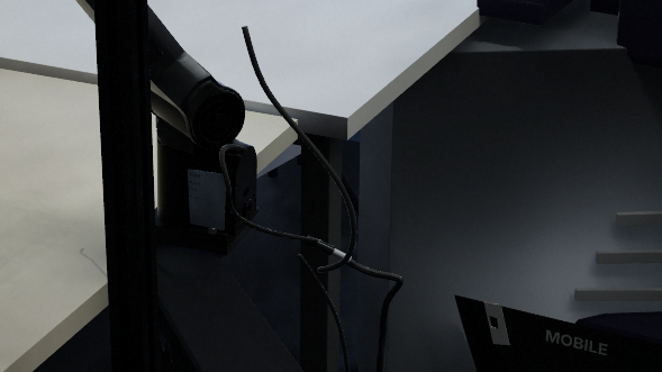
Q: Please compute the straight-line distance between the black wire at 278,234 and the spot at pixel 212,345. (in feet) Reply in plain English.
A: It comes to 0.4 feet.
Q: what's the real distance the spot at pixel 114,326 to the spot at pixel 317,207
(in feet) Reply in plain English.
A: 2.5 feet
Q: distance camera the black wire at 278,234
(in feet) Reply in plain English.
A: It's roughly 5.5 feet from the lens.
